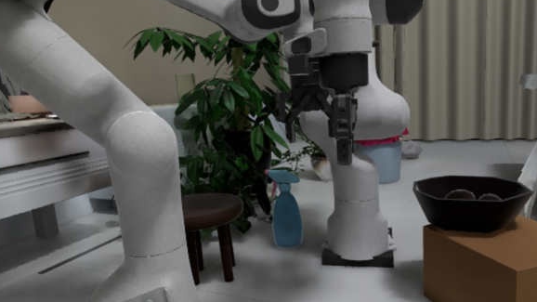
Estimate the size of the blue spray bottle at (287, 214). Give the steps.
Real size ≈ 15.2 cm
Edge pixels: (287, 191), (287, 247)
Apparent size = 247 − 191 = 56 px
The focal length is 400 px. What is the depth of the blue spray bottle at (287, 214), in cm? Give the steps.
Depth = focal length × real size ÷ apparent size = 400 × 15.2 ÷ 56 = 108.6 cm
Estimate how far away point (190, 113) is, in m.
1.59
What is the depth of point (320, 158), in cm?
178.8
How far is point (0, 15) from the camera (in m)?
0.56
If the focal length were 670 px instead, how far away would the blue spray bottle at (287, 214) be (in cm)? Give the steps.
Depth = focal length × real size ÷ apparent size = 670 × 15.2 ÷ 56 = 181.9 cm
